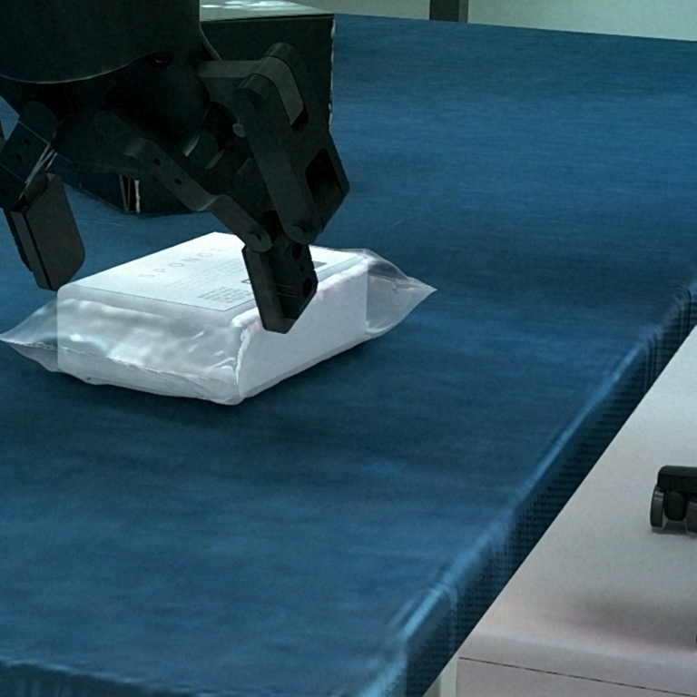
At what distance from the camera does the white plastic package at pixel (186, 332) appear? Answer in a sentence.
The white plastic package at pixel (186, 332) appears at a camera distance of 71.6 centimetres.

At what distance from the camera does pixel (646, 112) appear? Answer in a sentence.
Pixel (646, 112) appears at a camera distance of 130.8 centimetres.

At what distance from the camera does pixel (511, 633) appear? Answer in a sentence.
Pixel (511, 633) appears at a camera distance of 234.4 centimetres.

